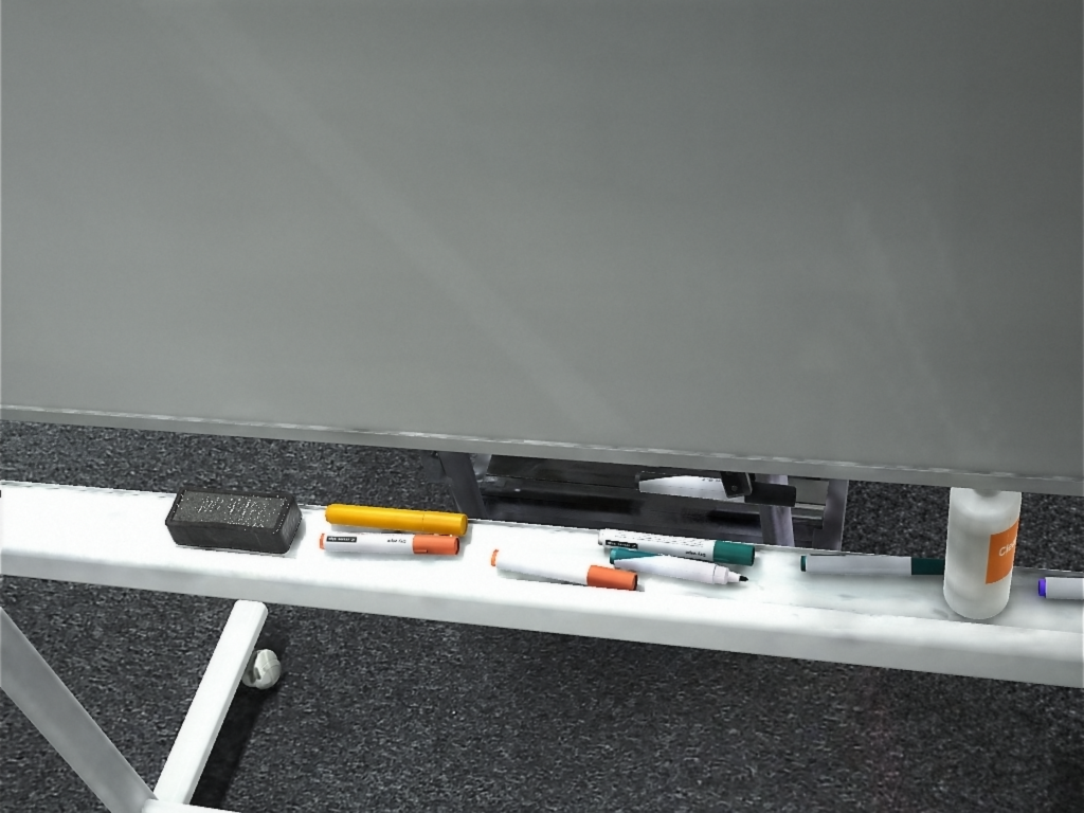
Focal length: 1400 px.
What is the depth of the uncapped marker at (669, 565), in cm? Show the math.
True span ≈ 12.5 cm
Edge pixels: (609, 555), (748, 579)
Apparent span = √((748 − 609)² + (579 − 555)²) = 141 px
Depth = focal length × true span / apparent span = 1400 × 12.5 / 141 = 124.1 cm
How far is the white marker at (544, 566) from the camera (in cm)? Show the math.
True span ≈ 9.2 cm
Edge pixels: (491, 557), (587, 574)
Apparent span = √((587 − 491)² + (574 − 557)²) = 97 px
Depth = focal length × true span / apparent span = 1400 × 9.2 / 97 = 132.8 cm
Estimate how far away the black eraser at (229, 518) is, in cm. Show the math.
True span ≈ 12.8 cm
Edge pixels: (168, 513), (298, 525)
Apparent span = √((298 − 168)² + (525 − 513)²) = 131 px
Depth = focal length × true span / apparent span = 1400 × 12.8 / 131 = 136.8 cm
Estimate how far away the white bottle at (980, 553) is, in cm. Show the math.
True span ≈ 5.1 cm
Edge pixels: (946, 551), (1013, 556)
Apparent span = √((1013 − 946)² + (556 − 551)²) = 67 px
Depth = focal length × true span / apparent span = 1400 × 5.1 / 67 = 106.6 cm
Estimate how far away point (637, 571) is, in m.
1.258
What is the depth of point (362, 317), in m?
1.011
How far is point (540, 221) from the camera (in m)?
0.897
